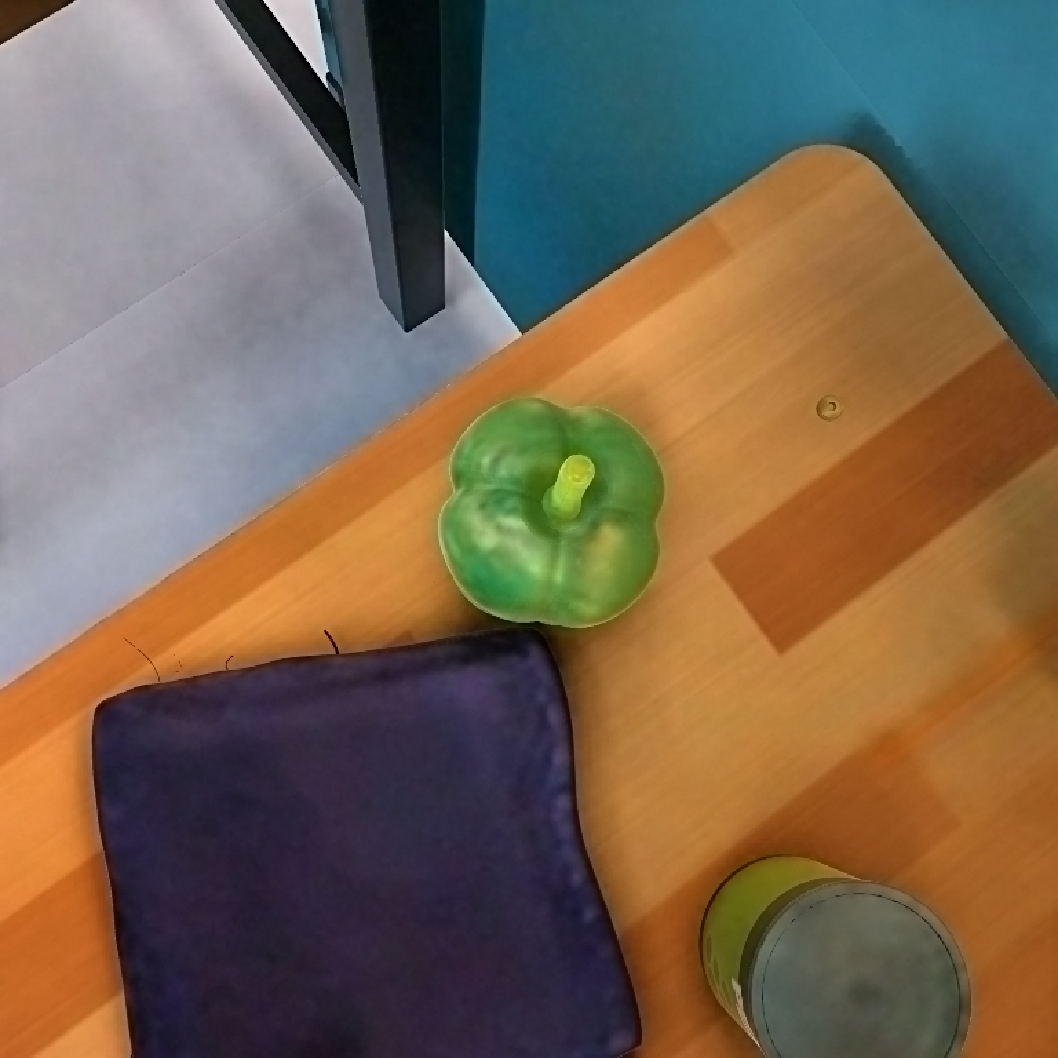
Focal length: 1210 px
Ignore everything else; how wide is the green bell pepper at (526, 464), in centimeters? Number only.
4
What distance separates the green bell pepper at (526, 464) from the camera, in centimeters? Number only.
24
Tell me how far into the scene the can at (769, 933) sits, measured from the camera. (in centimeters) Number only.
24
